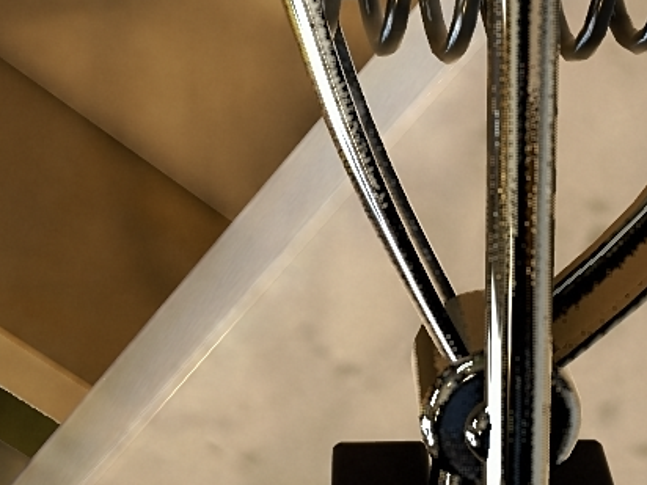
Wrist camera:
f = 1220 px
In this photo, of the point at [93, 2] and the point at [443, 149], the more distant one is the point at [93, 2].
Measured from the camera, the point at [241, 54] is 0.335 m away.
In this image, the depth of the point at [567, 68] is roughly 0.143 m.
